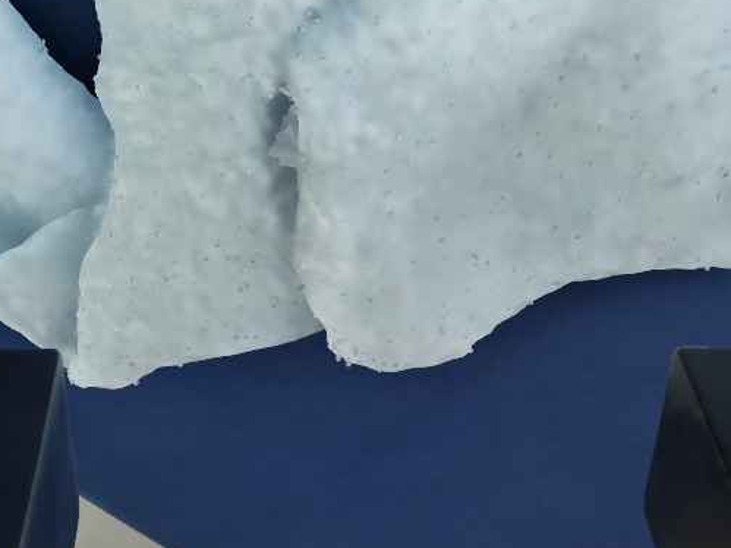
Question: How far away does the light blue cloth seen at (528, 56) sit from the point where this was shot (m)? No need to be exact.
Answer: 0.20 metres.

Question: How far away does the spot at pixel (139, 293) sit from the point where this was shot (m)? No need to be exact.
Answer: 0.21 metres.

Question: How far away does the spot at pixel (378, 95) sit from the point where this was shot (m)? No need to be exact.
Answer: 0.19 metres.

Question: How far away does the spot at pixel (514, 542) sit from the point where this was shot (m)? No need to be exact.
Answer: 0.32 metres.

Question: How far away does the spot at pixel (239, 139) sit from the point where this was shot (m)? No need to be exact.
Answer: 0.20 metres.

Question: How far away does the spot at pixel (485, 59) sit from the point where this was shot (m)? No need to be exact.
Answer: 0.19 metres.

